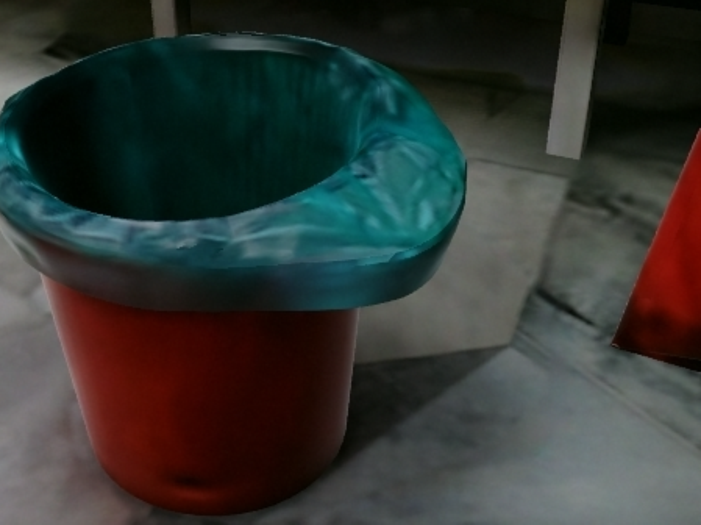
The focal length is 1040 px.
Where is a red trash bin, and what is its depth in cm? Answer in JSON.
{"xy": [327, 185], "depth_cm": 58.0}
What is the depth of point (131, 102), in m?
0.785
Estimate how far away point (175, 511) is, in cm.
74.9
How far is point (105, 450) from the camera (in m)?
0.754
